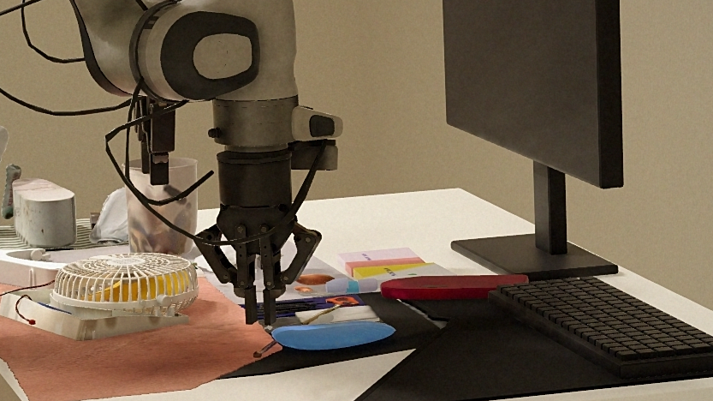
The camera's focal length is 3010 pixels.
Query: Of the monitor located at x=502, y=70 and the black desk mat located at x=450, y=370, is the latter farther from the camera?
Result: no
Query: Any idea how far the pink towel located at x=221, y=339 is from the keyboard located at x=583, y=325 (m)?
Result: 0.39
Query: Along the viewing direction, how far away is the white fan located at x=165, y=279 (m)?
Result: 3.30
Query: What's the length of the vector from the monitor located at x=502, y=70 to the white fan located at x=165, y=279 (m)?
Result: 0.54
